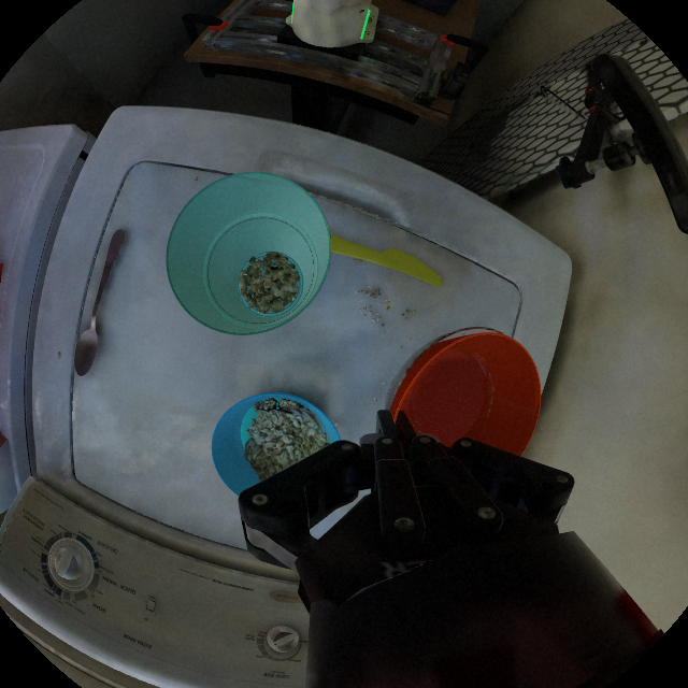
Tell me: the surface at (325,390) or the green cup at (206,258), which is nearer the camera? The green cup at (206,258)
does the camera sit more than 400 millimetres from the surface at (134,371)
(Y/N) N
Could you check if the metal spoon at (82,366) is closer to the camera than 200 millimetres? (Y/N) N
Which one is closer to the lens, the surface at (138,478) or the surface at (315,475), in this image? The surface at (315,475)
